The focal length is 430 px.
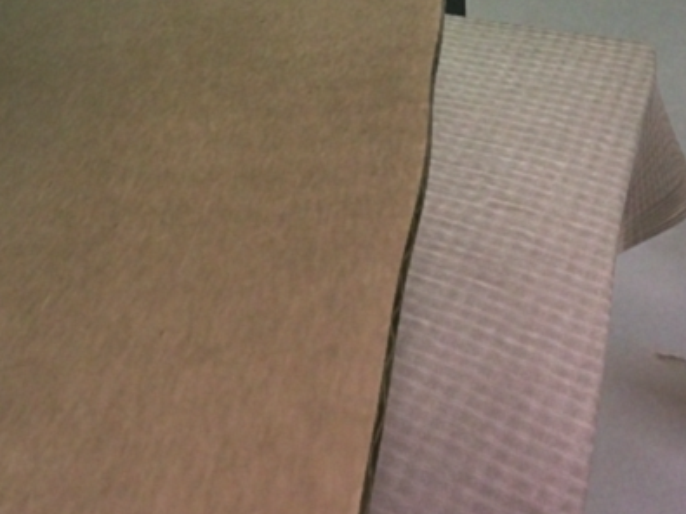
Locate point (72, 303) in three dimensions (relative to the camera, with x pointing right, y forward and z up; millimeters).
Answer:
(-38, 71, -6)

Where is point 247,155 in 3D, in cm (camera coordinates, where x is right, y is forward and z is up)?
(-1.6, 7.7, 1.8)

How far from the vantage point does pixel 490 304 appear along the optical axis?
22.7cm

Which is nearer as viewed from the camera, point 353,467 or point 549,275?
point 353,467

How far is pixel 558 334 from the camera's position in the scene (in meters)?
0.210

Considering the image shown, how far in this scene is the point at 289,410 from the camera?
5.3cm

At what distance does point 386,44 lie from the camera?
83 millimetres

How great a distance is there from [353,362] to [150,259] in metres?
0.037

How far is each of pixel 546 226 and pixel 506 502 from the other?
0.142 meters

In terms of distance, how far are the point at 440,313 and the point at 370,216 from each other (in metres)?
0.182

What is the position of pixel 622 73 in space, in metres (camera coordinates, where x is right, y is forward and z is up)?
(0.201, 0.265, 0.131)

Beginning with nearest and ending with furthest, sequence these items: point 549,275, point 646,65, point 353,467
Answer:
point 353,467
point 549,275
point 646,65

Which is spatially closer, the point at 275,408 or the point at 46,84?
the point at 275,408

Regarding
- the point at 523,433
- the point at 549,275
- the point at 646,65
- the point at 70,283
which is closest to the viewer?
the point at 70,283

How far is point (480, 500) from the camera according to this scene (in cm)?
19.4

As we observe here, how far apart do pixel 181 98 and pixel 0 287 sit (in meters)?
0.043

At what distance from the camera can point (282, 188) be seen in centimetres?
7.1

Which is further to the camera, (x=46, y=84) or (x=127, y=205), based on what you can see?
(x=46, y=84)

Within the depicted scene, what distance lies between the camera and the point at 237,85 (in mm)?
87

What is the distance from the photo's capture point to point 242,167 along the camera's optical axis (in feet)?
0.249

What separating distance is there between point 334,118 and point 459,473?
184 mm

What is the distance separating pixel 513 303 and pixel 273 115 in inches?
7.29

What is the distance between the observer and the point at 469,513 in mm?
193
